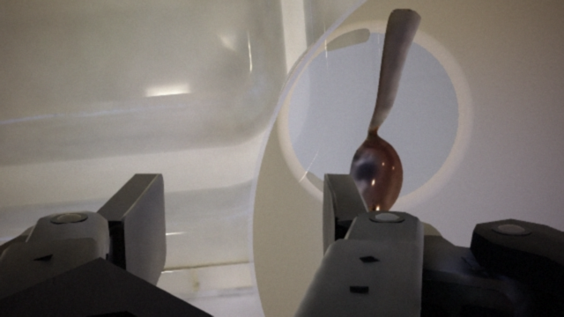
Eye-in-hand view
* **fingertip plane to pixel column 394, row 22:** 14cm
* **pixel column 171, row 211 lateral position vs fingertips:** left 5cm
* **pixel column 189, row 273 gripper-relative location:** left 4cm, then down 10cm, then forward 21cm
* **lateral gap from the fingertips to the metal spoon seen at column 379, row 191:** right 6cm
* **tool-frame planar fingertip move to pixel column 394, row 22:** right 6cm, then up 5cm
